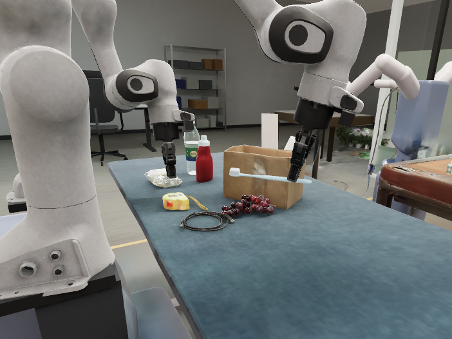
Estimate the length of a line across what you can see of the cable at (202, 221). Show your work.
Physical size ~ 14.1 cm
Edge pixels: (181, 221), (235, 221)
Size in pixels = 235 - 181 = 54 px
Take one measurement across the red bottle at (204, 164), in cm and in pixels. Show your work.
Physical size ~ 13.5 cm
Edge pixels: (204, 146), (204, 182)
Size in pixels = 182 - 146 = 36 px
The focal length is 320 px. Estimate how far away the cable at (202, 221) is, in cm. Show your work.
Depth = focal length * physical size / size in pixels = 320 * 14.1 / 54 = 83.6 cm
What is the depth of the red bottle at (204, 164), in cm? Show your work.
Depth = focal length * physical size / size in pixels = 320 * 13.5 / 36 = 120.0 cm
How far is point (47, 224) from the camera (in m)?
0.537
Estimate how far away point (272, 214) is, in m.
0.936
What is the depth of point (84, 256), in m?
0.565
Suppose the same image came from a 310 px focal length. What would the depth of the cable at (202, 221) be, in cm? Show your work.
Depth = focal length * physical size / size in pixels = 310 * 14.1 / 54 = 80.9 cm
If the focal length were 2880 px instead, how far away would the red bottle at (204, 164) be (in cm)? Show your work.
Depth = focal length * physical size / size in pixels = 2880 * 13.5 / 36 = 1080.0 cm
